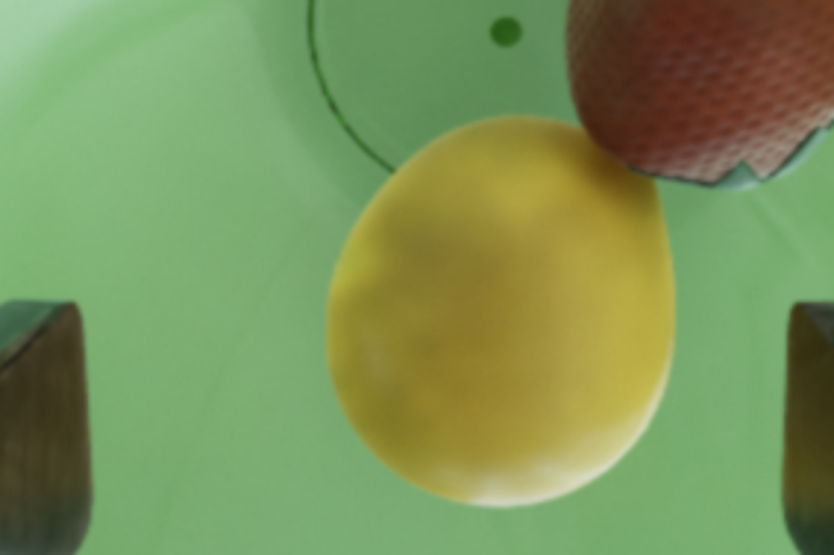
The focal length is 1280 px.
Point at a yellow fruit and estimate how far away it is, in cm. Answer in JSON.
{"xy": [456, 283], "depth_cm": 17.7}
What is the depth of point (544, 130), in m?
0.192
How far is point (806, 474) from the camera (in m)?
0.111
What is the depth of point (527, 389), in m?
0.174
